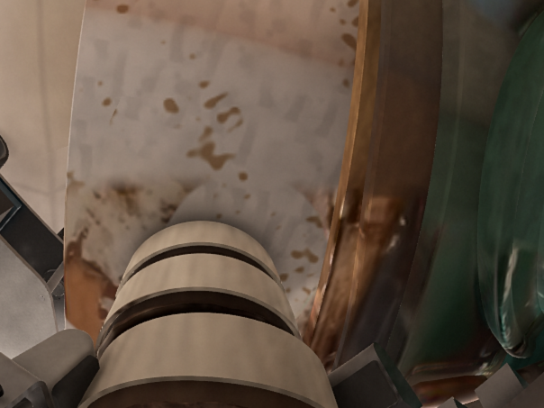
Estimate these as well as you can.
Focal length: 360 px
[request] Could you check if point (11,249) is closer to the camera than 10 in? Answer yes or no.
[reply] no
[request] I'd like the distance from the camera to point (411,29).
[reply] 6.6 in
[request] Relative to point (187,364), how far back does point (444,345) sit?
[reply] 4.8 in
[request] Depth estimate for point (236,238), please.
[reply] 7.4 in
